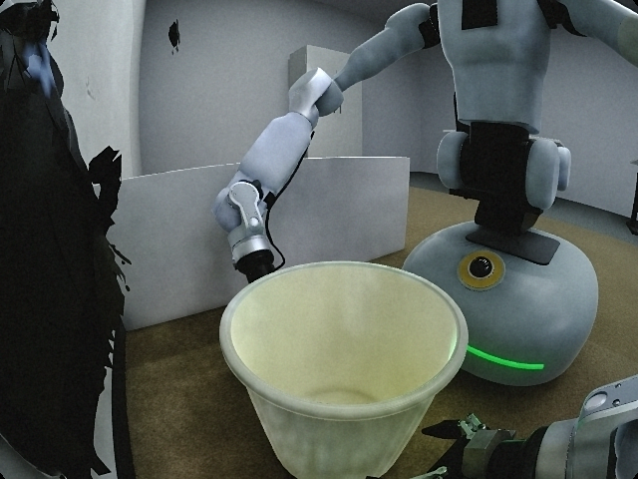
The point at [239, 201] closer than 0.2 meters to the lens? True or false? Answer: false
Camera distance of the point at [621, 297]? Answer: approximately 0.580 meters
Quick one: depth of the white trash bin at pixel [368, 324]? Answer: approximately 0.412 meters
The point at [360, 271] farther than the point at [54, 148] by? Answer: approximately 0.233 meters
